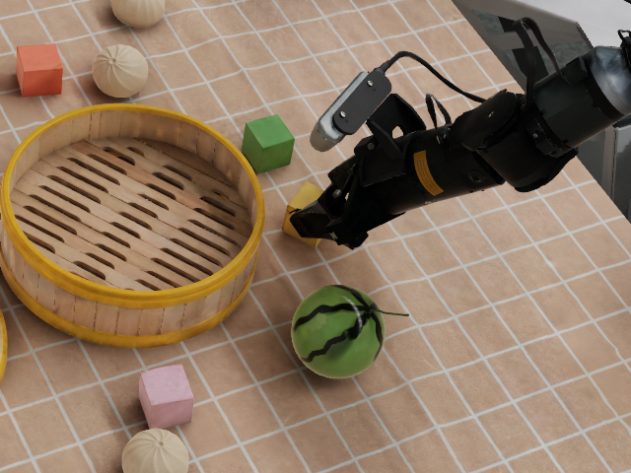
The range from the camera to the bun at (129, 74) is 154 cm.
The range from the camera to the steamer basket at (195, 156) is 149 cm.
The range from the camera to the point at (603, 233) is 155 cm.
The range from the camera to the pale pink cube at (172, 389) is 131 cm.
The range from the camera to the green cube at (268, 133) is 152 cm.
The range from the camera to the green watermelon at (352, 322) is 133 cm.
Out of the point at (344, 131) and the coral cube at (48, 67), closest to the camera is the point at (344, 131).
